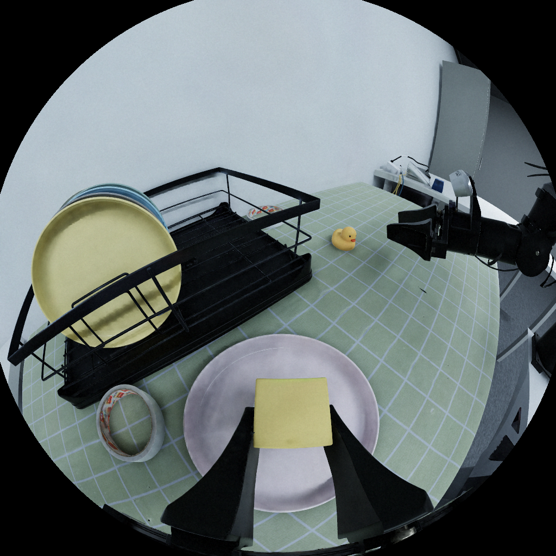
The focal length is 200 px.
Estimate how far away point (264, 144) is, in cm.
42.1
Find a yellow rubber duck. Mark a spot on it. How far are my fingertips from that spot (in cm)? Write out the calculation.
Where the fingertips would meet: at (290, 417), depth: about 8.9 cm
Yellow rubber duck: at (340, 240), depth: about 35.1 cm
Forward = object depth - fingertip depth = 35.1 - 8.9 = 26.2 cm
Right of the fingertips: about 10.7 cm
Down from the fingertips: about -14.4 cm
Distance = sqrt(forward^2 + right^2 + down^2) = sqrt(26.2^2 + 10.7^2 + (-14.4)^2) = 31.8 cm
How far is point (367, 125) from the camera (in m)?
0.582
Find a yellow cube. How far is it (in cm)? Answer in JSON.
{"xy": [278, 414], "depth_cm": 7.3}
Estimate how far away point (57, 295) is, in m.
0.123
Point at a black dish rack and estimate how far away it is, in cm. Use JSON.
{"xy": [216, 245], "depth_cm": 16.6}
